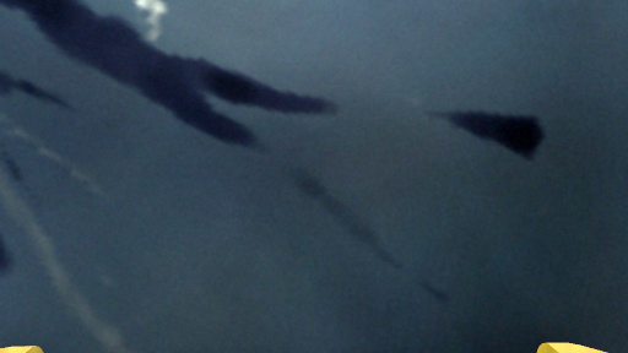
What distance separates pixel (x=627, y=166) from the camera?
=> around 13.3 cm
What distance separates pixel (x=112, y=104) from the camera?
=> around 13.2 cm
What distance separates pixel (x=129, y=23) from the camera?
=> around 13.3 cm
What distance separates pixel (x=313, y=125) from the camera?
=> around 13.0 cm
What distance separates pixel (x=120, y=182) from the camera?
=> around 13.0 cm
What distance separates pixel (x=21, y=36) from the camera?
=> around 12.7 cm
